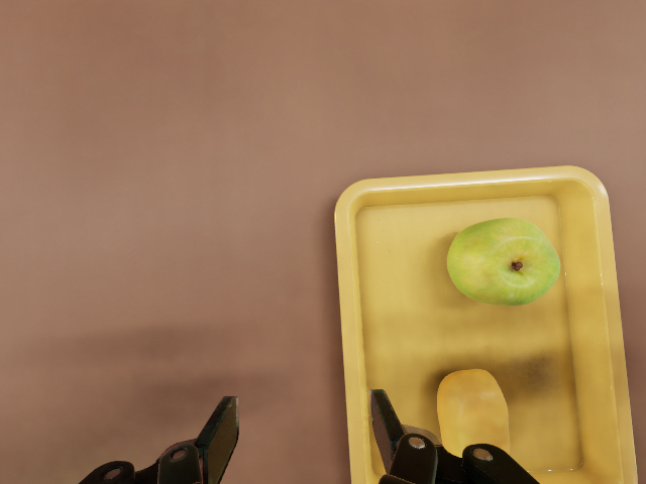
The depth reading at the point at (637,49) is 32 cm.
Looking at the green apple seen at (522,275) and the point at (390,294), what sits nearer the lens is the green apple seen at (522,275).
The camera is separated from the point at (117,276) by 30 cm.
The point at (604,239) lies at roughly 28 cm from the camera.
